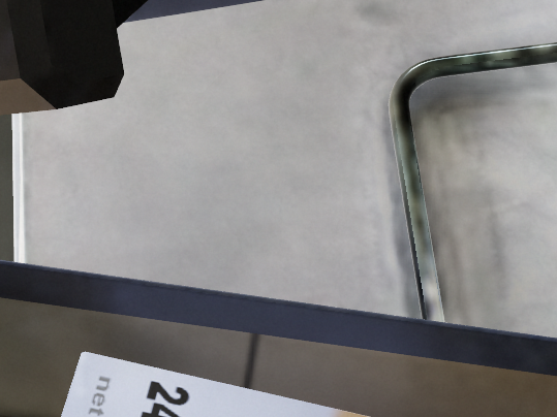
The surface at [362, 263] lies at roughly 88.4 centimetres from the camera.
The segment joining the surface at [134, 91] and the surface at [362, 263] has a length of 12.4 centimetres.
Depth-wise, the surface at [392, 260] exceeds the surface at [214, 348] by 12.7 centimetres.
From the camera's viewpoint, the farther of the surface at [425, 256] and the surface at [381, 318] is the surface at [425, 256].
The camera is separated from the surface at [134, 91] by 91.8 centimetres.
